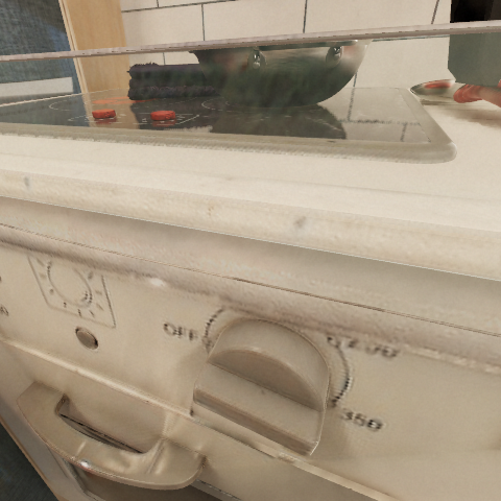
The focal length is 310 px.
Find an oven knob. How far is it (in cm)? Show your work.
Position in the image: (284, 388)
Edge pixels: (209, 349), (326, 406)
Span in pixels = √((326 - 209)² + (406 - 349)²) = 130 px
Actual span ≈ 3.8 cm
Depth = focal length · actual span / span in pixels = 310 · 3.8 / 130 = 9.1 cm
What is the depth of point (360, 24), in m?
0.261
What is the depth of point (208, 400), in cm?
9.5
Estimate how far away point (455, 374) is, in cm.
8.4
